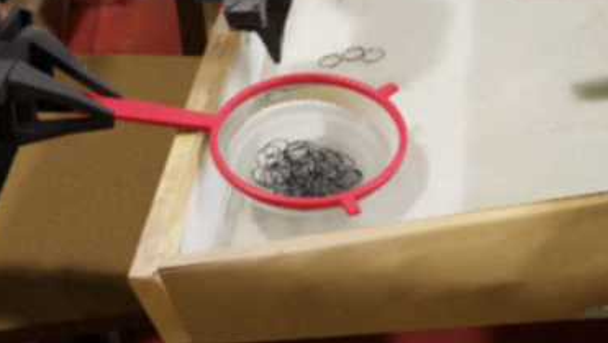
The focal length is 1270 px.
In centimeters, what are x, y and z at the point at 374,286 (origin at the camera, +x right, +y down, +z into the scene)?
(4.2, 6.8, 76.1)

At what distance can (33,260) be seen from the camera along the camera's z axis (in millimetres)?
1154

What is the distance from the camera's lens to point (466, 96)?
95.5cm

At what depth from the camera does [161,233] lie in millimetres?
809

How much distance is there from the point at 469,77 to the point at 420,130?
7.0 centimetres

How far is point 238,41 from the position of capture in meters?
0.994

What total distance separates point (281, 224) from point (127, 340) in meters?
0.793

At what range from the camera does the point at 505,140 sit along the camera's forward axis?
2.948 ft

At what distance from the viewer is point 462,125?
92.6cm

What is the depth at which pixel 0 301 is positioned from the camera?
3.663 ft

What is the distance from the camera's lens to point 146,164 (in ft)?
4.096

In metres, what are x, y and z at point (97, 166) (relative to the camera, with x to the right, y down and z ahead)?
(-0.206, -0.005, 1.251)

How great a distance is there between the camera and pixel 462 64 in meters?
0.991

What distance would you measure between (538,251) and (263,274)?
0.534ft

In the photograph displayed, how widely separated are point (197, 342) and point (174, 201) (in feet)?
0.308

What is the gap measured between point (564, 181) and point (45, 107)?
38.0 cm

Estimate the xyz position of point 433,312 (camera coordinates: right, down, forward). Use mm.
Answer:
(77, 84, 768)

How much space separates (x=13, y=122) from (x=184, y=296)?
0.678 ft
